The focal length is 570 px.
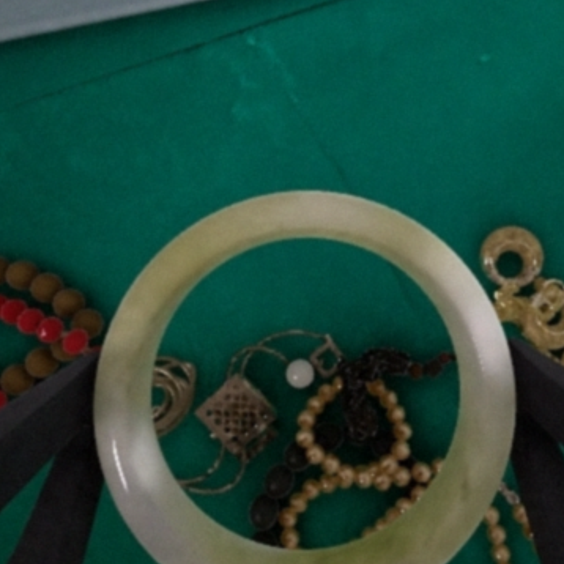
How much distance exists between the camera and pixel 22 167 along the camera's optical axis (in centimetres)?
25.6

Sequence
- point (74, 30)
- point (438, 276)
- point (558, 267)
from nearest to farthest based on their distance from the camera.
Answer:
point (438, 276) < point (558, 267) < point (74, 30)

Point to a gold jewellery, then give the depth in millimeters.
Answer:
(533,314), 230 millimeters

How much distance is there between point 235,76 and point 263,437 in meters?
0.158

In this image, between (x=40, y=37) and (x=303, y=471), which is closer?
(x=303, y=471)

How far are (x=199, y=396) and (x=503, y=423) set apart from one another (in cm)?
16.2

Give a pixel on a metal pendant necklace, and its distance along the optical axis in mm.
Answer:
(233, 445), 232 mm

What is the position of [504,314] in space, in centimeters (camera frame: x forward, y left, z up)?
(23.6, -9.5, -1.4)

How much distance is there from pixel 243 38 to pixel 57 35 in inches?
3.32

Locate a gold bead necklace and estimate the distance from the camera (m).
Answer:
[314,405], 0.231 m

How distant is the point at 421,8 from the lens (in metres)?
0.252

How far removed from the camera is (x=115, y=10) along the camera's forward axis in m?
0.249

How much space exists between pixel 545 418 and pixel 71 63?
0.812 feet

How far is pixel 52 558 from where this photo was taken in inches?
3.90

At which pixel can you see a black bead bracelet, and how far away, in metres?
[263, 517], 0.228 metres

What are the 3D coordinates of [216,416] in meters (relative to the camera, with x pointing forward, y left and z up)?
(0.231, 0.025, -0.053)

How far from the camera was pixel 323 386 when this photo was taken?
0.236m

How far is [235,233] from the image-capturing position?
10.4cm

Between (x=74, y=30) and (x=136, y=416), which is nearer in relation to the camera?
(x=136, y=416)

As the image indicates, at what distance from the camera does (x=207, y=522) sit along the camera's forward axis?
0.115 metres

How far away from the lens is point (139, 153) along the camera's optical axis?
25.4cm
